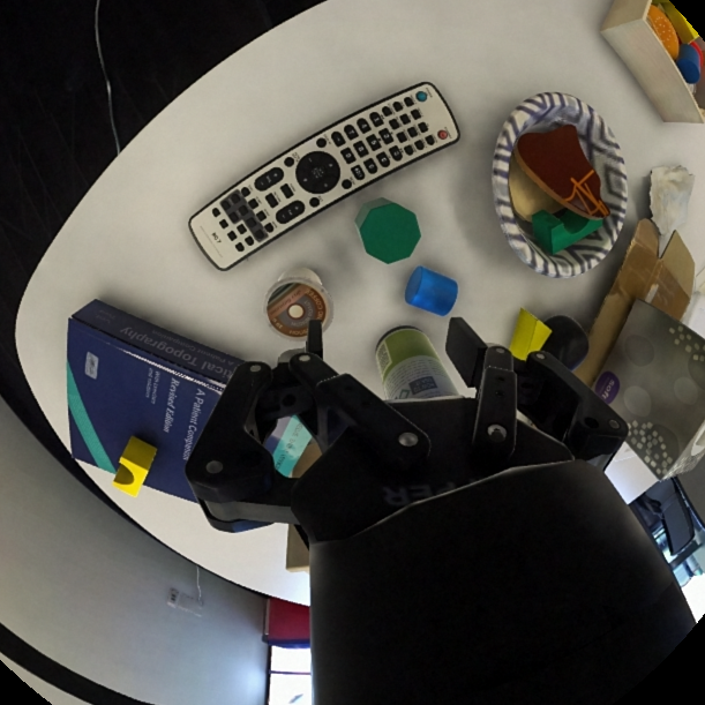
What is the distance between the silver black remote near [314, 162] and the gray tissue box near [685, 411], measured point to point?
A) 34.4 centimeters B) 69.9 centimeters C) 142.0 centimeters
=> A) 34.4 centimeters
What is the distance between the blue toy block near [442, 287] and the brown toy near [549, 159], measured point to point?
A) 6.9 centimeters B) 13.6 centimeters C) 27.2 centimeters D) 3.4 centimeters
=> B) 13.6 centimeters
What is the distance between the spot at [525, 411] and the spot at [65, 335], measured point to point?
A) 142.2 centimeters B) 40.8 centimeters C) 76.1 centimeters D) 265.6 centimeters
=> B) 40.8 centimeters
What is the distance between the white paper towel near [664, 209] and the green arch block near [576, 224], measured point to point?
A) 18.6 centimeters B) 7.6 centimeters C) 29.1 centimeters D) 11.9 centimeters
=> A) 18.6 centimeters
